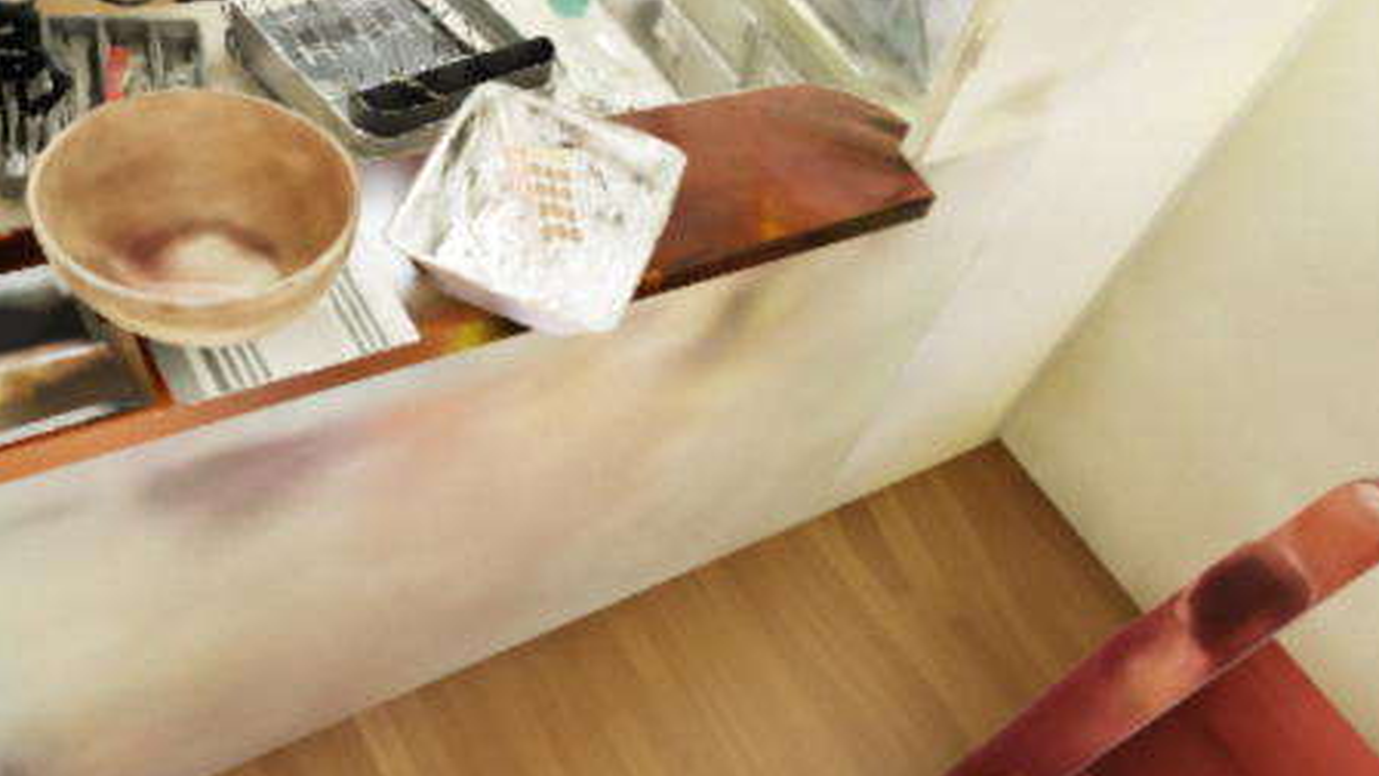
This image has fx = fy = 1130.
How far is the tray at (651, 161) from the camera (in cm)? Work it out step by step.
True span ≈ 25.9 cm
Edges: (424, 165), (650, 255)
Span in the image = √((650 − 424)² + (255 − 165)²) = 243 px
Depth = focal length × true span ÷ span in the image = 1130 × 25.9 ÷ 243 = 120.4 cm
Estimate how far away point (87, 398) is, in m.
1.01
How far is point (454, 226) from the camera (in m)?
1.26
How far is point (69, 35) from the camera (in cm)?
148.4
